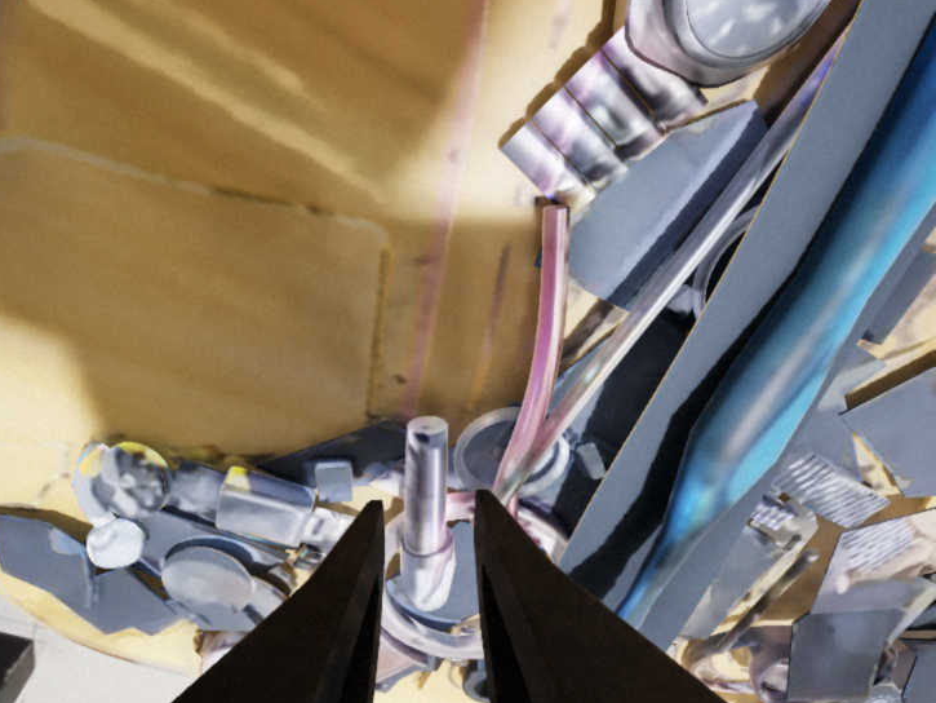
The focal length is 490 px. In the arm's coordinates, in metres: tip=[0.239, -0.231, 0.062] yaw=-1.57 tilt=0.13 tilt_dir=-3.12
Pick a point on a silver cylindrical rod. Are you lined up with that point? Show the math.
Silver cylindrical rod: at (429, 583)
Spot straight below the gripper: (428, 475)
Offset right in the picture ~ 0.000 m
Offset up in the picture ~ -0.030 m
Picture right, in the arm's axes = (cos(yaw), sin(yaw)) = (cos(-1.57), sin(-1.57)) = (0.001, -1.000)
Picture up, in the arm's axes = (-sin(yaw), cos(yaw)) = (1.000, 0.001)
Move = offset right * picture right + offset up * picture up = 0.000 * (0.001, -1.000) + (-0.030) * (1.000, 0.001) = (-0.030, 0.000) m
Target = tip + move = (0.239, -0.231) + (-0.030, 0.000) = (0.209, -0.231) m
Length of the move = sqrt((-0.030)**2 + 0.000**2) = 0.030 m
Lined up (within 0.02 m)? 0.030 >= 0.02, so no
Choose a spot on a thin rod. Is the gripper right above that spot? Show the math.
Thin rod: at (682, 260)
Spot straight below the gripper: (428, 475)
Offset right in the picture ~ 0.049 m
Offset up in the picture ~ 0.055 m
Picture right, in the arm's axes = (cos(yaw), sin(yaw)) = (cos(-1.57), sin(-1.57)) = (0.001, -1.000)
Picture up, in the arm's axes = (-sin(yaw), cos(yaw)) = (1.000, 0.001)
Move = offset right * picture right + offset up * picture up = 0.049 * (0.001, -1.000) + 0.055 * (1.000, 0.001) = (0.055, -0.049) m
Target = tip + move = (0.239, -0.231) + (0.055, -0.049) = (0.294, -0.280) m
Length of the move = sqrt(0.055**2 + (-0.049)**2) = 0.074 m
Lined up (within 0.02 m)? 0.074 >= 0.02, so no
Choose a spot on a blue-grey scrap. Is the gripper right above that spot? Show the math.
Blue-grey scrap: at (29, 553)
Spot straight below the gripper: (428, 475)
Offset right in the picture ~ -0.116 m
Offset up in the picture ~ -0.038 m
Picture right, in the arm's axes = (cos(yaw), sin(yaw)) = (cos(-1.57), sin(-1.57)) = (0.001, -1.000)
Picture up, in the arm's axes = (-sin(yaw), cos(yaw)) = (1.000, 0.001)
Move = offset right * picture right + offset up * picture up = -0.116 * (0.001, -1.000) + (-0.038) * (1.000, 0.001) = (-0.038, 0.116) m
Target = tip + move = (0.239, -0.231) + (-0.038, 0.116) = (0.201, -0.115) m
Length of the move = sqrt((-0.038)**2 + 0.116**2) = 0.122 m
Lined up (within 0.02 m)? 0.122 >= 0.02, so no
